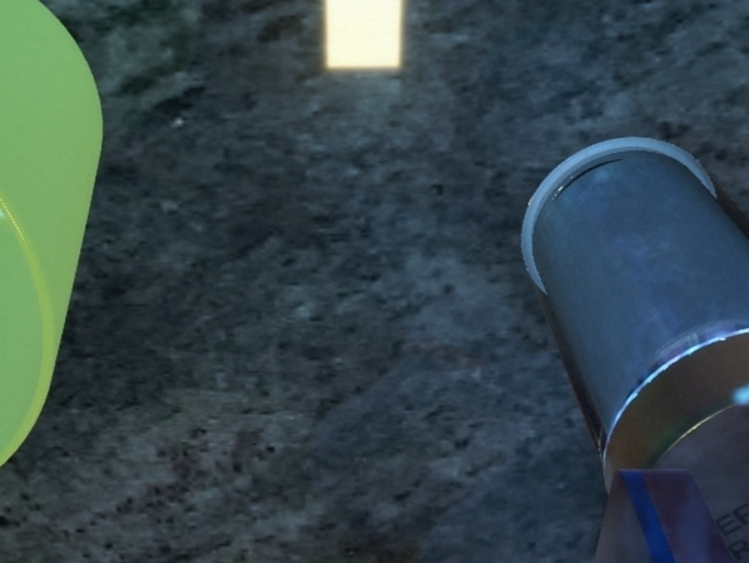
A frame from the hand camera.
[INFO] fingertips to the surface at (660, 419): 5.6 cm
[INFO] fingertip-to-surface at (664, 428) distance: 5.5 cm
